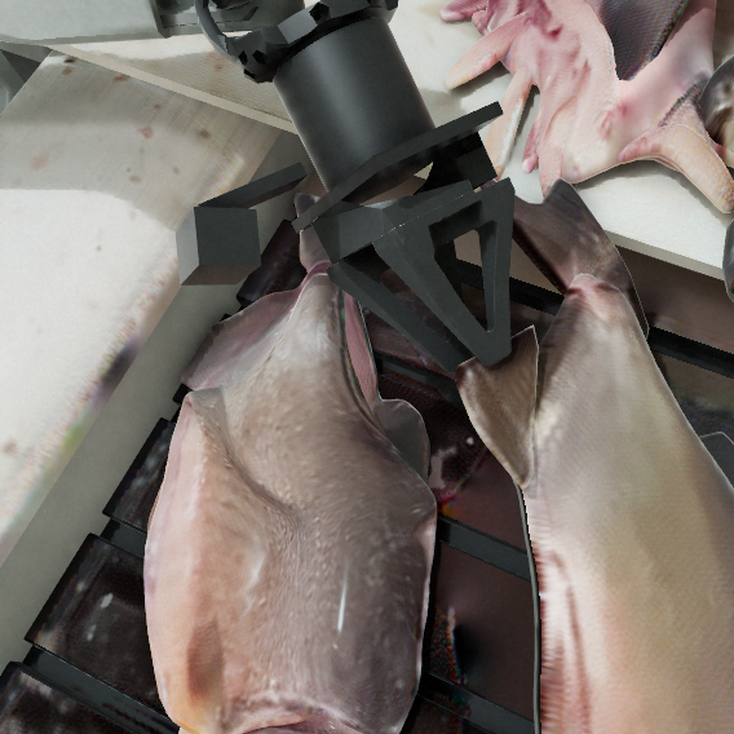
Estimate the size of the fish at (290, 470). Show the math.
Physical size: about 25.7 cm
Edges: (290, 316), (290, 723)
Size in the image = 723 - 316 = 407 px
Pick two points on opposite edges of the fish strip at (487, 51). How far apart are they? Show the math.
Physical size: about 6.4 cm
Edges: (443, 84), (532, 19)
Size in the image = sqrt((532 - 443)^2 + (84 - 19)^2) = 110 px
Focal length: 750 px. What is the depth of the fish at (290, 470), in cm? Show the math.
Depth = focal length * physical size / size in the image = 750 * 25.7 / 407 = 47.4 cm
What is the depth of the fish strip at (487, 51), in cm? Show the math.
Depth = focal length * physical size / size in the image = 750 * 6.4 / 110 = 43.6 cm
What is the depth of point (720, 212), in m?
0.41
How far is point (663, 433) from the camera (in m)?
0.38
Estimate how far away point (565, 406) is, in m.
0.36
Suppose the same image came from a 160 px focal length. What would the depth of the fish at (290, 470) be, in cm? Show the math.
Depth = focal length * physical size / size in the image = 160 * 25.7 / 407 = 10.1 cm
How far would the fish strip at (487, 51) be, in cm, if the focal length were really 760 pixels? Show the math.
Depth = focal length * physical size / size in the image = 760 * 6.4 / 110 = 44.2 cm
